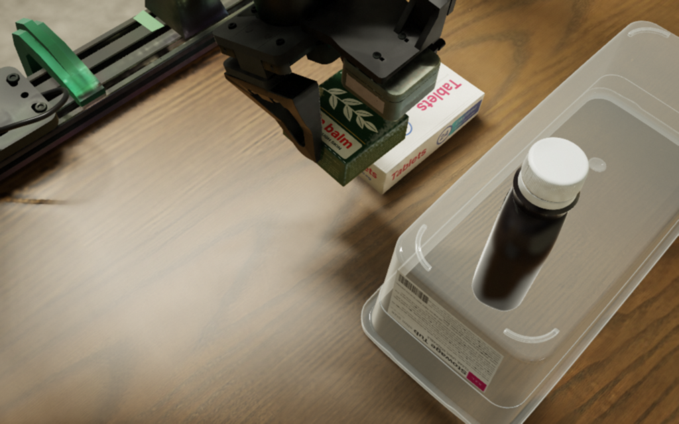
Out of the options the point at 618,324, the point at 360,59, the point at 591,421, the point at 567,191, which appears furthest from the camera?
the point at 618,324

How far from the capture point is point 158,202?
0.596m

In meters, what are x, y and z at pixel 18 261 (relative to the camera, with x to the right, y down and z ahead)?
(-0.230, 0.035, 0.562)

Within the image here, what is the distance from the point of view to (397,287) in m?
0.487

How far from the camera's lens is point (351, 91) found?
441 mm

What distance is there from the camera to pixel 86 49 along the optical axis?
65.2 centimetres

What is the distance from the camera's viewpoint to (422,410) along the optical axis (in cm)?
52.0

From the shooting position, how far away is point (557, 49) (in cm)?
71.0

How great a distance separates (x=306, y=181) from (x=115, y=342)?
18.8cm

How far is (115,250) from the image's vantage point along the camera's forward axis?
572 millimetres

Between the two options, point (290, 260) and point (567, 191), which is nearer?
point (567, 191)

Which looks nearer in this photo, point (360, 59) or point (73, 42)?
point (360, 59)

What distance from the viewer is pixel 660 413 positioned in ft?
1.734

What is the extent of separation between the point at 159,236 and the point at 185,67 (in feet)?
0.555

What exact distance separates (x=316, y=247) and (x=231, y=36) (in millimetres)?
182

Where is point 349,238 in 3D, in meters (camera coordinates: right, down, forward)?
(0.007, 0.020, 0.589)

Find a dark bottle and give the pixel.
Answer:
(516, 256)

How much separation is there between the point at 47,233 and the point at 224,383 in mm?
178
